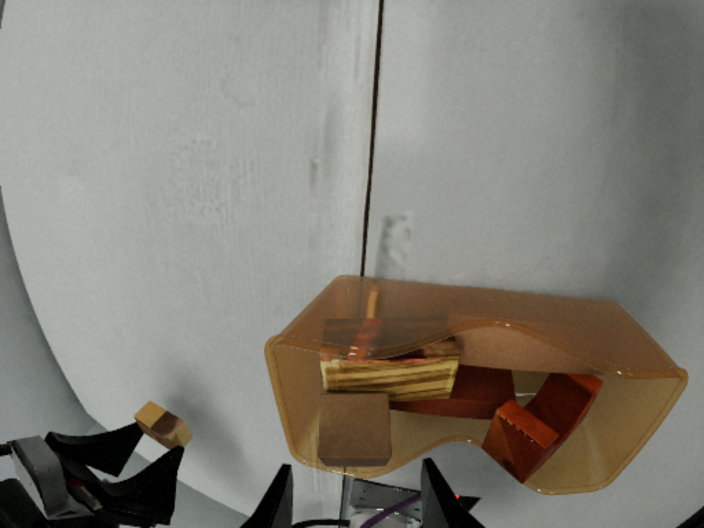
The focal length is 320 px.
the orange brown wood block at (509, 435) camera depth = 10.7 cm
deeper object, the point at (318, 96) vs the point at (418, 491) = the point at (418, 491)
the point at (527, 230) observed depth = 12.8 cm
the point at (172, 0) compared to the point at (212, 338), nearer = the point at (172, 0)
the point at (312, 63) depth (from camera) = 13.4 cm
3D distance between the orange brown wood block at (509, 435) and the point at (418, 491) = 18.4 cm
true distance the point at (172, 0) to the point at (696, 318) = 39.1 cm
d(the point at (212, 338), the point at (318, 96)) = 19.5 cm
